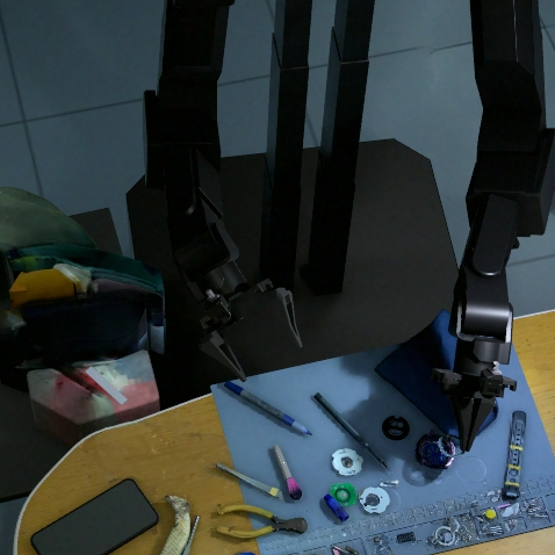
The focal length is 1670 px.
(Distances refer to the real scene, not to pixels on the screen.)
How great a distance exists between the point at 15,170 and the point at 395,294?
91.9 cm

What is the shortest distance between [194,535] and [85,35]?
1822mm

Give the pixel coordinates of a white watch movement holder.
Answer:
(343, 461)

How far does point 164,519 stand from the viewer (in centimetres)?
221.1

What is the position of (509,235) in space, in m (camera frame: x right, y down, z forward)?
(0.311, -0.057, 2.244)

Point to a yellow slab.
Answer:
(42,286)

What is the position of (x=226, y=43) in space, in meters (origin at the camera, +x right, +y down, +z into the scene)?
(-0.114, -0.526, 3.761)

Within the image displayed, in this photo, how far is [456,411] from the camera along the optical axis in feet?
7.27

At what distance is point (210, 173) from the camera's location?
2.35 meters

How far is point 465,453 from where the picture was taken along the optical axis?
227.6 centimetres

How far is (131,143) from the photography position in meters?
3.60

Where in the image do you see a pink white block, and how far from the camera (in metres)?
[88, 406], 2.605 metres

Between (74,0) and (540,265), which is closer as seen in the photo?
(540,265)

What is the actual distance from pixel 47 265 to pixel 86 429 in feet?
0.89

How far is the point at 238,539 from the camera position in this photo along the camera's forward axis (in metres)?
2.20

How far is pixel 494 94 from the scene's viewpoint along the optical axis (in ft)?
7.75

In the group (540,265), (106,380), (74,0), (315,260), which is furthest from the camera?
(74,0)

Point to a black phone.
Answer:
(77, 530)

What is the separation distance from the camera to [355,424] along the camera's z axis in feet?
7.53

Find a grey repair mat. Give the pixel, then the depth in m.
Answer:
(237, 418), 2.293 m

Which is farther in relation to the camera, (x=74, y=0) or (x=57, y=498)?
(x=74, y=0)

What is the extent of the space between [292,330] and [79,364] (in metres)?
0.58
